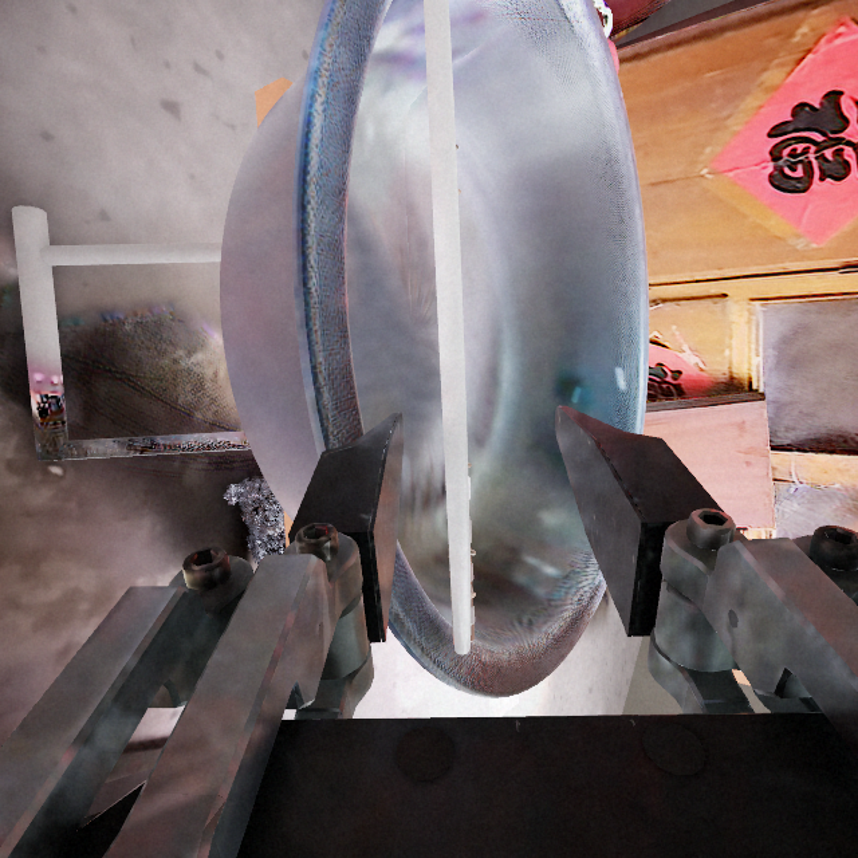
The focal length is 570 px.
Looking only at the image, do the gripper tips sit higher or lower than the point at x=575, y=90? lower
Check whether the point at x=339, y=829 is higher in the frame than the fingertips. no
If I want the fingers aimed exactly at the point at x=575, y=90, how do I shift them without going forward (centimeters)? right: 8 centimeters / up: 10 centimeters
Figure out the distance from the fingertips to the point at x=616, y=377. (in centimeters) 35 centimeters
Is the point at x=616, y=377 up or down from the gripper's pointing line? down
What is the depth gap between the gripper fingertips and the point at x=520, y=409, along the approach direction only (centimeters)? 31 centimeters
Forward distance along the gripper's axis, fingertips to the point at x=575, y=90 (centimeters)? 29 centimeters
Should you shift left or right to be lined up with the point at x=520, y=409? right
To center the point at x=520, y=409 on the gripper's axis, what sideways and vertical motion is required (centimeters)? right: 6 centimeters / down: 12 centimeters
